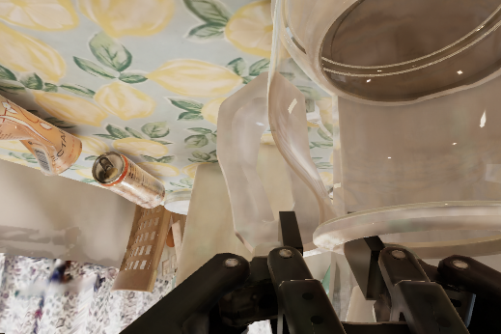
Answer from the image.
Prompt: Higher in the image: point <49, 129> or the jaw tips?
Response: point <49, 129>

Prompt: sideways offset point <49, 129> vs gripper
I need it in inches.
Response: left by 11.3

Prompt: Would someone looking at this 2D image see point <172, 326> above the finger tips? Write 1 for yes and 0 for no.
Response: 0

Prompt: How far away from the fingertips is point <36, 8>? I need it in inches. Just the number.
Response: 11.3

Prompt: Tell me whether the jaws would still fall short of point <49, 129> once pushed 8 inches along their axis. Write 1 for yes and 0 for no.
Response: 1

